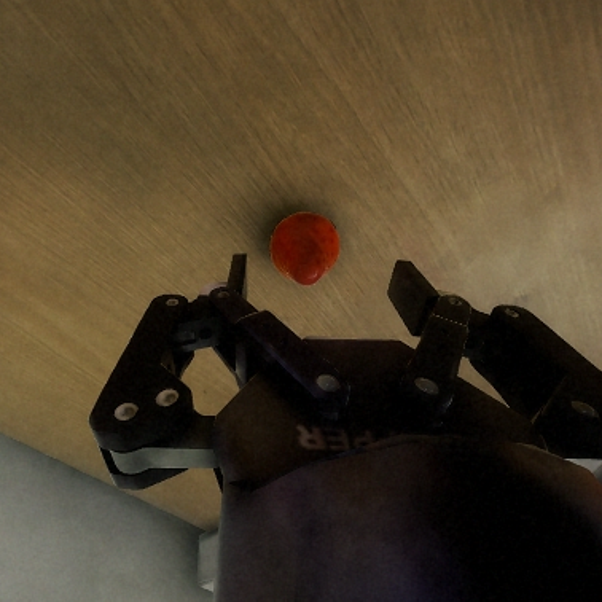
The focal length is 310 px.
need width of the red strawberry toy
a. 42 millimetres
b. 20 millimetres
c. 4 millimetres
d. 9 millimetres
a

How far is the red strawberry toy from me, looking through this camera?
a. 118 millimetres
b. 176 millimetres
b

